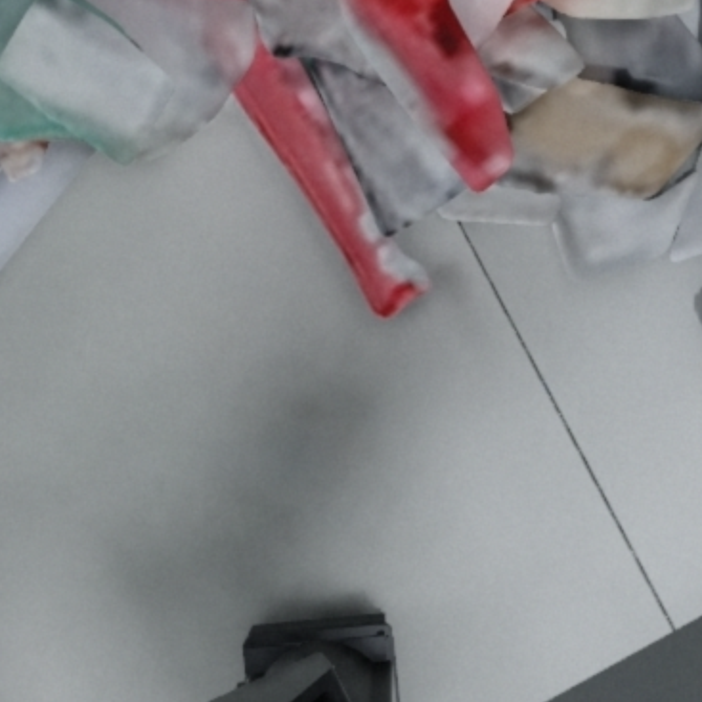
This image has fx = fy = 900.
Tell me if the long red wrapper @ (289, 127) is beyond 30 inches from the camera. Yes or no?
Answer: no
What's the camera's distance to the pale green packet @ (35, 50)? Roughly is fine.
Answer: roughly 14 inches
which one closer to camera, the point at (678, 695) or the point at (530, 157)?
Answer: the point at (530, 157)
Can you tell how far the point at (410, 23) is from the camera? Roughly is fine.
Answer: roughly 12 inches
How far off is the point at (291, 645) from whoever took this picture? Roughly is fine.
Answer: roughly 15 inches
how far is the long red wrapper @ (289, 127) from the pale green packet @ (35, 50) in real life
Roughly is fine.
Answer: roughly 4 inches
